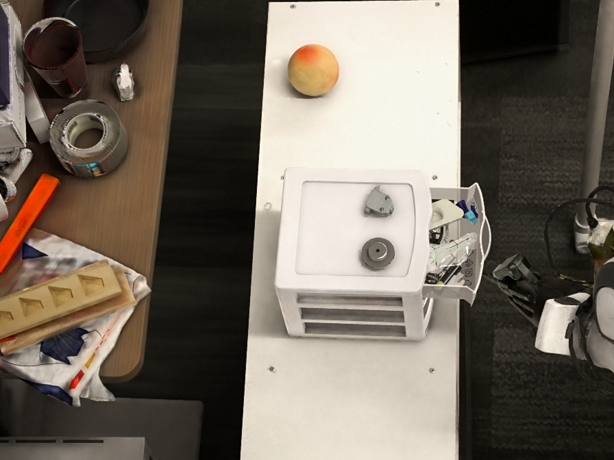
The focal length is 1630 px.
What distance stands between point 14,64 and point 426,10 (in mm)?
636

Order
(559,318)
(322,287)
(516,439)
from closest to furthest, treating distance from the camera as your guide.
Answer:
(559,318)
(322,287)
(516,439)

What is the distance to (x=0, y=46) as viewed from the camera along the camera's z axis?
2414 mm

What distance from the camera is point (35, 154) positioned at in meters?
2.552

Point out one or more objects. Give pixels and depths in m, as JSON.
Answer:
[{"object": "maroon cup", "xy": [57, 58], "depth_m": 2.574}, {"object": "beige rectangular block", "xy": [38, 323], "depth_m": 2.387}, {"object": "duct tape roll", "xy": [64, 135], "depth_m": 2.505}, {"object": "peach", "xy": [322, 65], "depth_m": 2.403}]

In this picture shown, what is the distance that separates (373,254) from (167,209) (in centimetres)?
121.6

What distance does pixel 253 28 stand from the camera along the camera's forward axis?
3.453 metres

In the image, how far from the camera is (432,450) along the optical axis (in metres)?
2.214

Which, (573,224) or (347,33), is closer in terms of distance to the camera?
(347,33)

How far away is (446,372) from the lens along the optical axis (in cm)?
225.8

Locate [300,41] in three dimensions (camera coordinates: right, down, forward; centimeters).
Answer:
(-1.0, -29.0, 250.2)

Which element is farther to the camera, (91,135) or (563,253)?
(563,253)

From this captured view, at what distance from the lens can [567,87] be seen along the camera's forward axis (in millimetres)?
3320

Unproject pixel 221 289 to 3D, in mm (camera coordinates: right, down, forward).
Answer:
(-168, 117, 3208)

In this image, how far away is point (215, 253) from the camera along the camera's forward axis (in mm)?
3241

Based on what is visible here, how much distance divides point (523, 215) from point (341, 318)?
105.8 cm

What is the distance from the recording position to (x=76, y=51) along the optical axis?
2.469 metres

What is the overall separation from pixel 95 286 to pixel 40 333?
105 millimetres
